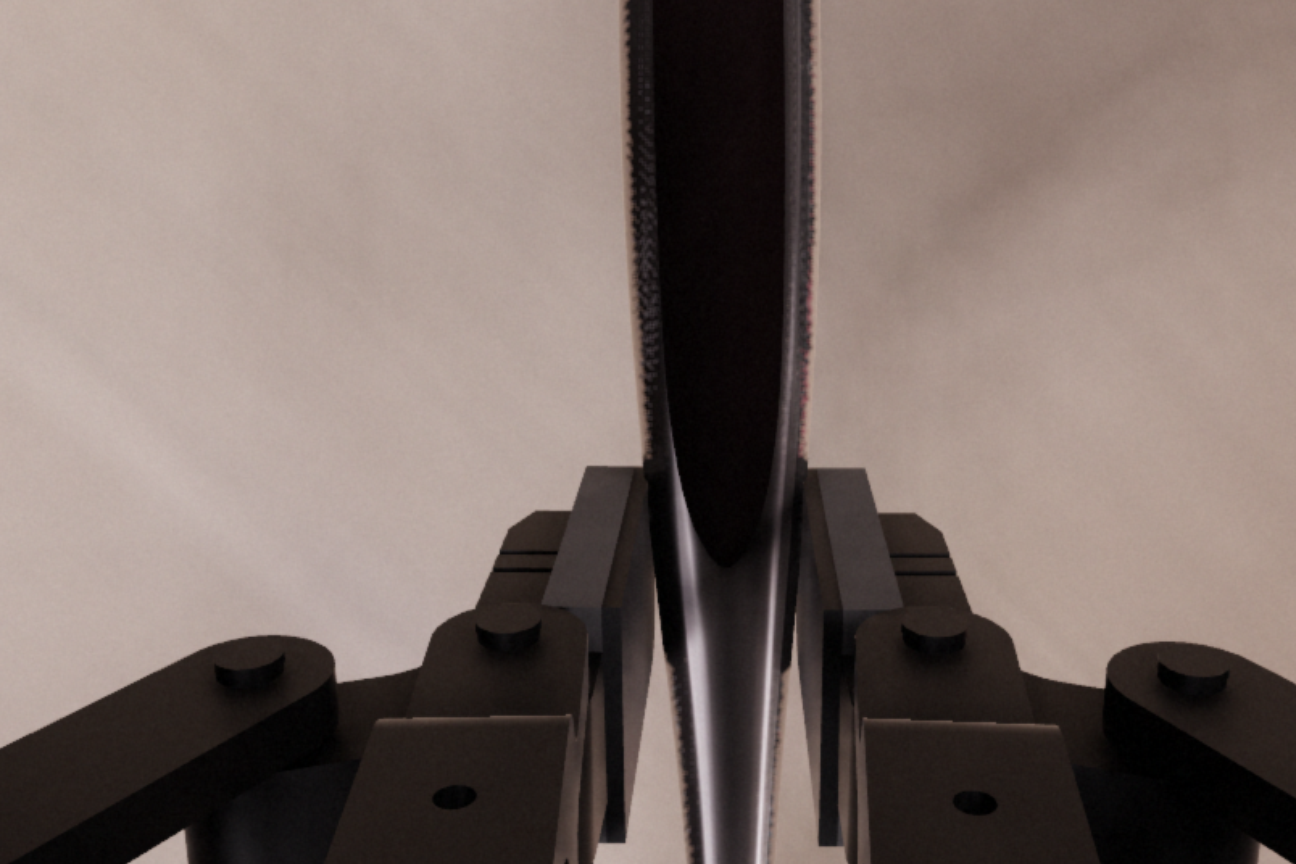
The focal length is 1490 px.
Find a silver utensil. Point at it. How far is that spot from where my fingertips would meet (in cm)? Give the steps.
Where the fingertips would meet: at (725, 580), depth ≈ 15.3 cm
Silver utensil: at (748, 94), depth ≈ 13.4 cm
Forward = object depth - fingertip depth = 13.4 - 15.3 = -1.9 cm
Right of the fingertips ≈ 0.2 cm
Down from the fingertips ≈ -4.7 cm
Straight-line distance = sqrt(forward^2 + right^2 + down^2) = sqrt((-1.9)^2 + 0.2^2 + (-4.7)^2) = 5.1 cm
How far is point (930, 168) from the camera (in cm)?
22.1
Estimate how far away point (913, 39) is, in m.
0.216
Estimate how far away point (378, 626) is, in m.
0.243
